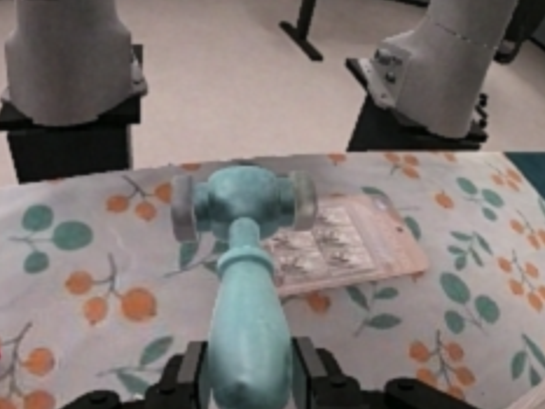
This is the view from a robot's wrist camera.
Input: How much distance separates the camera from the teal toy hammer near (228, 192)?
(A) 0.283 metres
(B) 0.411 metres
(C) 0.134 metres
(D) 0.195 metres
Output: D
Input: From this vantage point, how far off is point (494, 195)?
(A) 2.296 metres
(B) 1.064 metres
(C) 0.228 metres
(D) 0.493 metres
Output: D
Input: Range to point (445, 26)?
(A) 0.342 metres
(B) 0.243 metres
(C) 0.172 metres
(D) 0.482 metres
Output: D
Input: I'd like to know which is nearer the camera: point (132, 307) or point (57, 61).
(A) point (132, 307)
(B) point (57, 61)
Output: A
Input: Please report the distance between the lens and point (90, 122).
(A) 0.230 metres
(B) 0.431 metres
(C) 0.122 metres
Output: B
Input: From this vantage point, how far off is point (543, 265)?
(A) 0.700 metres
(B) 0.416 metres
Output: B
Input: Distance of point (429, 209) from the lens?
(A) 0.438 metres
(B) 0.658 metres
Output: A
Input: Estimate the true distance between point (429, 209) and the teal toy hammer near (228, 192).
(A) 0.135 metres
(B) 0.309 metres
(C) 0.204 metres
Output: B
